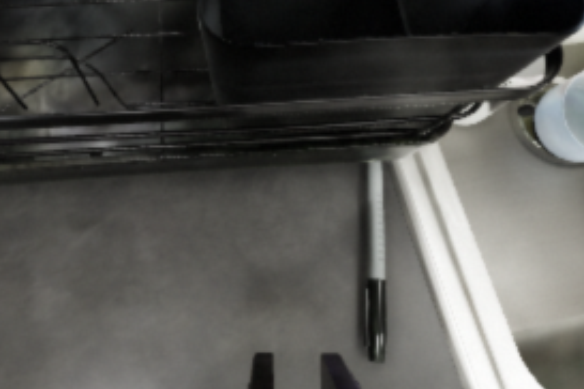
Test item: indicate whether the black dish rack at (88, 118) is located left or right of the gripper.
left

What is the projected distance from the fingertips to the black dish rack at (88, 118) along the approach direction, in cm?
around 1.8 cm

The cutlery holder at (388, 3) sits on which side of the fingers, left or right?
right

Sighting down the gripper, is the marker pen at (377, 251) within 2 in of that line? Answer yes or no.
no

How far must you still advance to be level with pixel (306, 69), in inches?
around 0.3 in

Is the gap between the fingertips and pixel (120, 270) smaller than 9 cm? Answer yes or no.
no

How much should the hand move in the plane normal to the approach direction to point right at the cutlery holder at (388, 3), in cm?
3.8 cm right, then 14.1 cm up

